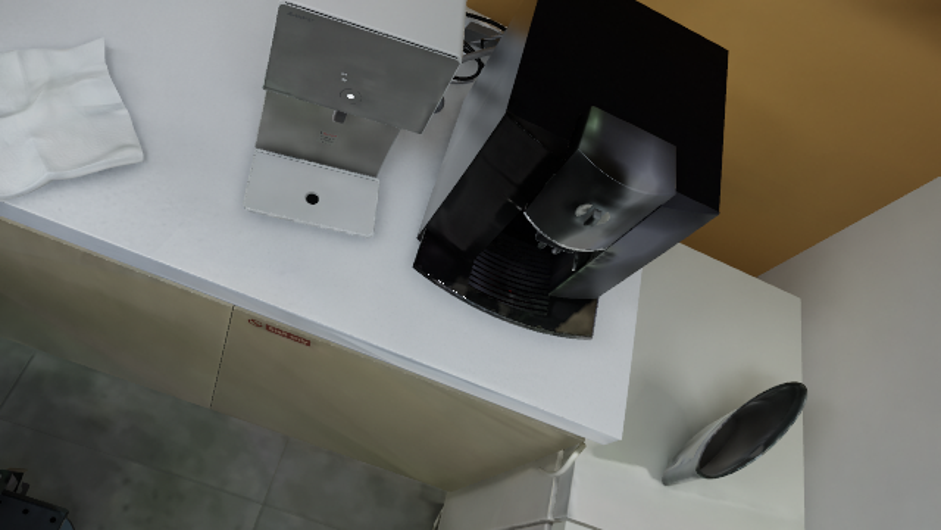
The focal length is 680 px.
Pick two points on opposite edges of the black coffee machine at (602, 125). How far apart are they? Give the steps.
True size ≈ 46.6 cm
Edges: (531, 329), (645, 4)
Size in pixels = √((645 − 531)² + (329 − 4)²) = 344 px
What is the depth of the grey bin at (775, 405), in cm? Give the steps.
True size ≈ 27.6 cm
Edges: (663, 485), (807, 396)
Size in pixels = √((807 − 663)² + (485 − 396)²) = 169 px
Depth = focal length × true size ÷ size in pixels = 680 × 27.6 ÷ 169 = 111.1 cm
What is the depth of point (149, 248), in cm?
85.3
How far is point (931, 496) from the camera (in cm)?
102.6
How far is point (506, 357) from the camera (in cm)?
98.0
